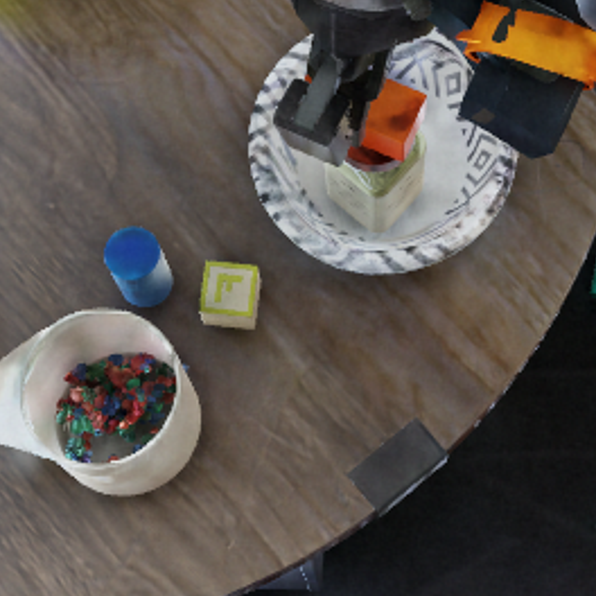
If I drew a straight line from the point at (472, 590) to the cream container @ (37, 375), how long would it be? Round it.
Approximately 114 centimeters.
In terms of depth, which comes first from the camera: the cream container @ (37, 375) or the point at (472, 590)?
The cream container @ (37, 375).
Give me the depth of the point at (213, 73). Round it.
Approximately 92 centimeters.
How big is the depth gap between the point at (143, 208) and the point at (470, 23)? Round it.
Approximately 34 centimeters.
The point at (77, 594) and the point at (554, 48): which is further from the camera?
The point at (77, 594).
